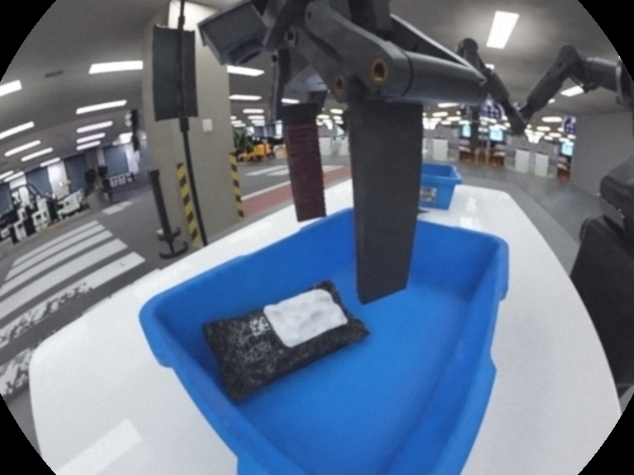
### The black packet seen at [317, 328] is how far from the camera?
That's 7.8 inches.

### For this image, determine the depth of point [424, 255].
Roughly 11.3 inches.

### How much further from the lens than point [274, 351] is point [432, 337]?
It's 1.1 inches farther away.

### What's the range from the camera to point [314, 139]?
Roughly 6.1 inches.

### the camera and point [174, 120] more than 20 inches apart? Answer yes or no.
yes

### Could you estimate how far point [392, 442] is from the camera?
Estimated at 4.6 inches.

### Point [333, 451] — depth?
Its depth is about 4.6 inches.

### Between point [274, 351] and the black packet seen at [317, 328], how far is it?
About 1.7 inches apart.

